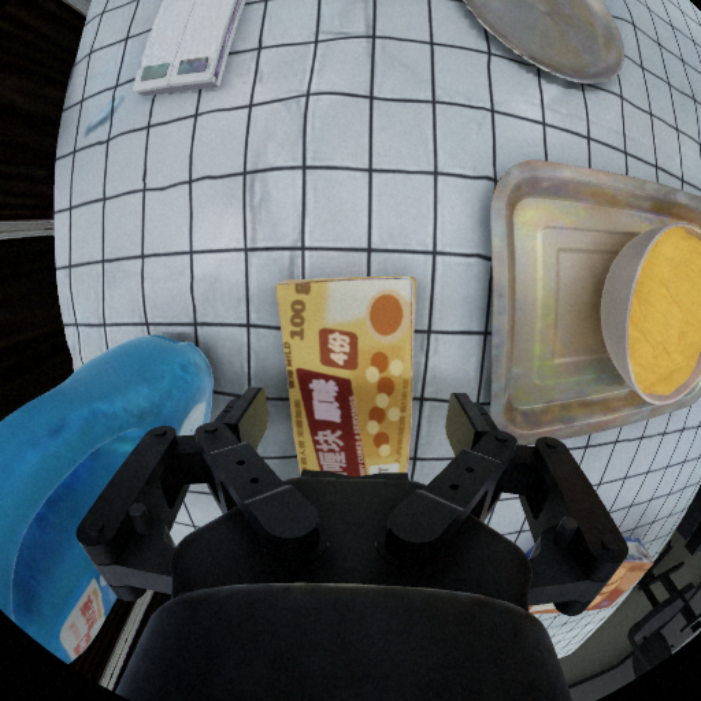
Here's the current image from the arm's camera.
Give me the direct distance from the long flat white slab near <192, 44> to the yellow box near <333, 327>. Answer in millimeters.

207 mm

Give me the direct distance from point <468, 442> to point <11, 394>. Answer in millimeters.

604 mm

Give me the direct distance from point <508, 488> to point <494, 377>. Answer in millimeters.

97 mm

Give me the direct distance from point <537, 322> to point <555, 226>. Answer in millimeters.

63 mm

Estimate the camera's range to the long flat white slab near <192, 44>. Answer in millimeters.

131 mm

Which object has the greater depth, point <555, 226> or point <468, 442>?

Point <555, 226>

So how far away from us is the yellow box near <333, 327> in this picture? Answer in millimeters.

178 mm

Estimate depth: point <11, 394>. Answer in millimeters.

326 mm

